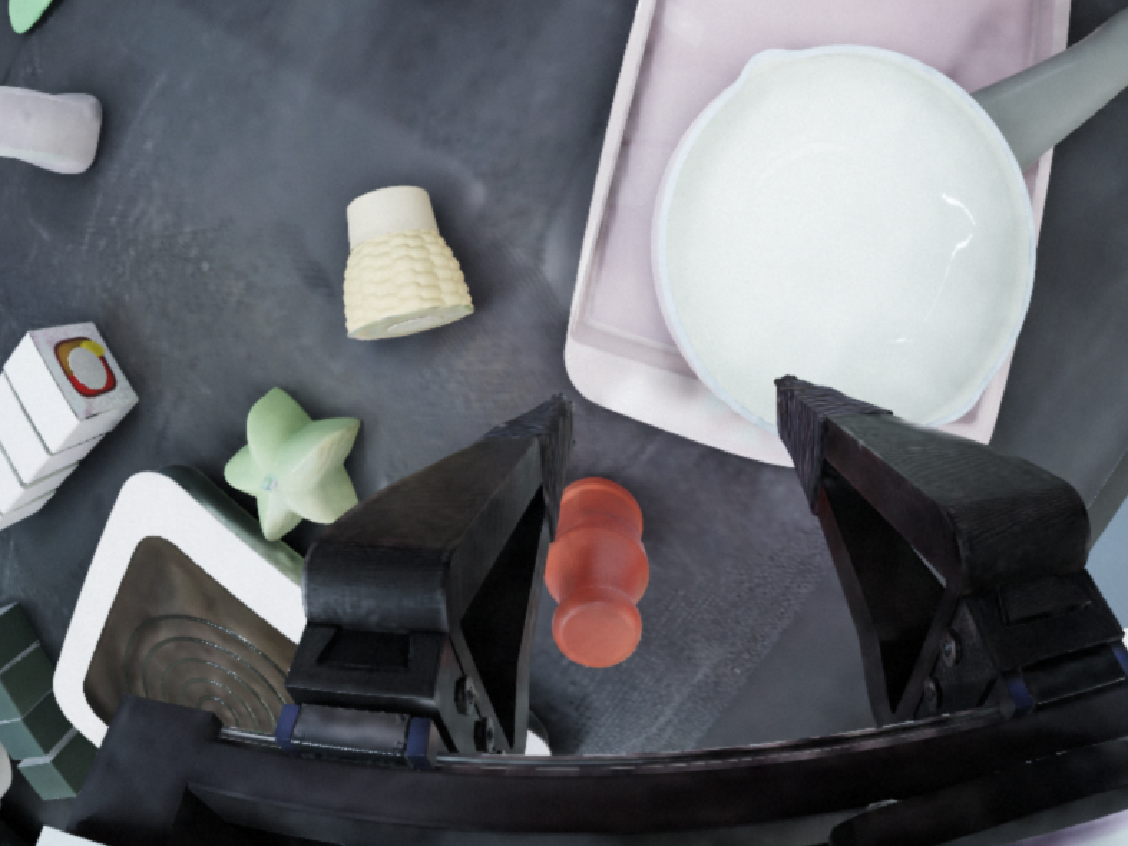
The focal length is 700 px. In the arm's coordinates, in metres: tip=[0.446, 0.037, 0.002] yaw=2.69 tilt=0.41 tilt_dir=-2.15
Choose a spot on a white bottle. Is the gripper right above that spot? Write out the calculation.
White bottle: at (45, 125)
Where the gripper would land: (654, 354)
Offset right in the image: about -0.201 m
Offset up in the image: about 0.093 m
Image right, in the arm's axes = (cos(yaw), sin(yaw)) = (cos(2.69), sin(2.69)) = (-0.900, 0.436)
Image up, in the arm's axes = (-sin(yaw), cos(yaw)) = (-0.436, -0.900)
Move = offset right * image right + offset up * image up = -0.201 * (-0.900, 0.436) + 0.093 * (-0.436, -0.900) = (0.140, -0.171) m
Target = tip + move = (0.446, 0.037) + (0.140, -0.171) = (0.586, -0.134) m
Distance to move = sqrt(0.140^2 + (-0.171)^2) = 0.221 m
Lined up (within 0.02 m)? 0.221 >= 0.02, so no
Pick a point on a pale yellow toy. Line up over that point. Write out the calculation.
Pale yellow toy: at (400, 267)
Where the gripper would land: (654, 354)
Offset right in the image: about -0.069 m
Offset up in the image: about 0.032 m
Image right, in the arm's axes = (cos(yaw), sin(yaw)) = (cos(2.69), sin(2.69)) = (-0.900, 0.436)
Image up, in the arm's axes = (-sin(yaw), cos(yaw)) = (-0.436, -0.900)
Move = offset right * image right + offset up * image up = -0.069 * (-0.900, 0.436) + 0.032 * (-0.436, -0.900) = (0.048, -0.059) m
Target = tip + move = (0.446, 0.037) + (0.048, -0.059) = (0.494, -0.022) m
Distance to move = sqrt(0.048^2 + (-0.059)^2) = 0.076 m
Lined up to begin with (within 0.02 m)? 0.076 >= 0.02, so no
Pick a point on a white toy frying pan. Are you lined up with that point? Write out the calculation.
White toy frying pan: at (800, 263)
Where the gripper would land: (654, 354)
Offset right in the image: about 0.047 m
Offset up in the image: about 0.026 m
Image right, in the arm's axes = (cos(yaw), sin(yaw)) = (cos(2.69), sin(2.69)) = (-0.900, 0.436)
Image up, in the arm's axes = (-sin(yaw), cos(yaw)) = (-0.436, -0.900)
Move = offset right * image right + offset up * image up = 0.047 * (-0.900, 0.436) + 0.026 * (-0.436, -0.900) = (-0.054, -0.003) m
Target = tip + move = (0.446, 0.037) + (-0.054, -0.003) = (0.392, 0.034) m
Distance to move = sqrt((-0.054)^2 + (-0.003)^2) = 0.054 m
Lined up (within 0.02 m)? 0.054 >= 0.02, so no
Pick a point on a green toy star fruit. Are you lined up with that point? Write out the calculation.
Green toy star fruit: at (280, 473)
Where the gripper would land: (654, 354)
Offset right in the image: about -0.117 m
Offset up in the image: about -0.027 m
Image right, in the arm's axes = (cos(yaw), sin(yaw)) = (cos(2.69), sin(2.69)) = (-0.900, 0.436)
Image up, in the arm's axes = (-sin(yaw), cos(yaw)) = (-0.436, -0.900)
Move = offset right * image right + offset up * image up = -0.117 * (-0.900, 0.436) + (-0.027) * (-0.436, -0.900) = (0.117, -0.027) m
Target = tip + move = (0.446, 0.037) + (0.117, -0.027) = (0.563, 0.010) m
Distance to move = sqrt(0.117^2 + (-0.027)^2) = 0.120 m
Lined up (within 0.02 m)? 0.120 >= 0.02, so no
